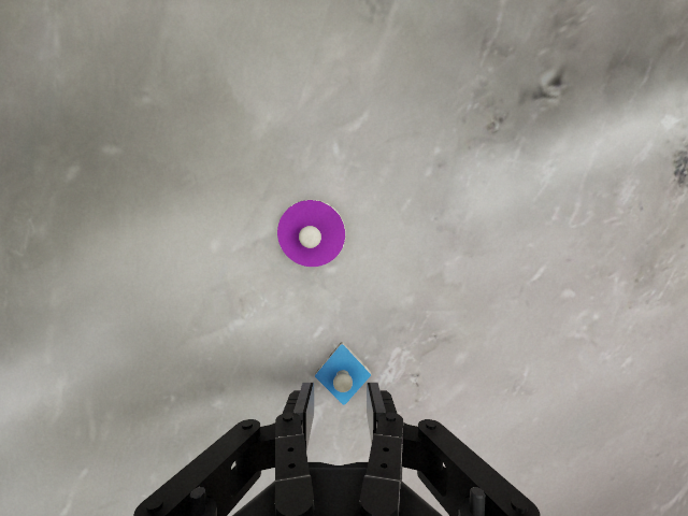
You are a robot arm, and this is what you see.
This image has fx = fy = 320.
Estimate depth: point x=547, y=296. Tell me briefly.
Answer: 0.211 meters, roughly.
Looking at this photo, is point x=189, y=353 or point x=577, y=23 farther from where the picture was taken? Answer in a sentence.
Answer: I think point x=189, y=353.
Estimate the distance between the camera and point x=48, y=413. Tell me briefly.
Answer: 0.237 meters or so.
Camera distance of point x=403, y=30? Answer in a sentence.
Answer: It's 0.170 meters away.
From the camera, how far is point x=383, y=475? Tell me briefly.
Answer: Roughly 0.112 meters from the viewpoint.
